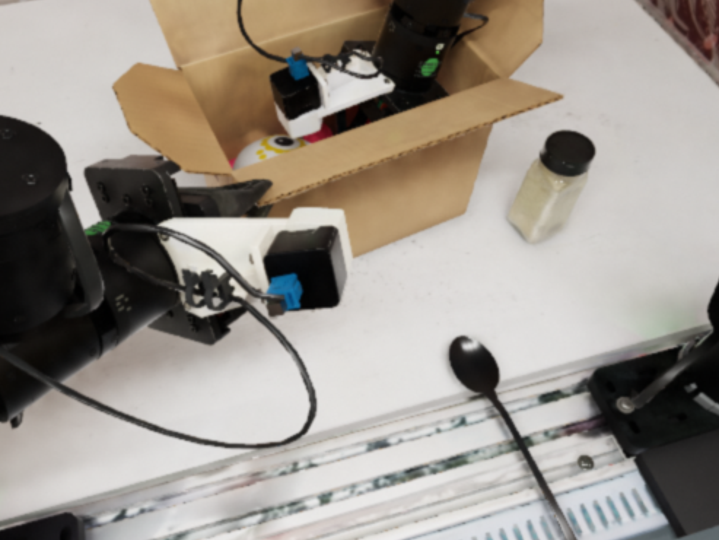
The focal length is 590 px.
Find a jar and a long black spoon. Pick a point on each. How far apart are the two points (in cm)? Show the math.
Jar: pixel (533, 206), depth ≈ 54.4 cm
Long black spoon: pixel (468, 359), depth ≈ 50.9 cm
Offset across the image ≈ 15.4 cm
Depth offset = 54.4 − 50.9 = 3.5 cm
Straight-line distance = √(offset across the image² + depth offset²) = √(15.4² + 3.5²) = 15.8 cm
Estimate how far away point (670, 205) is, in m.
0.599
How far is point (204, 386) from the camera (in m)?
0.504
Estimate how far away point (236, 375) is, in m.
0.508
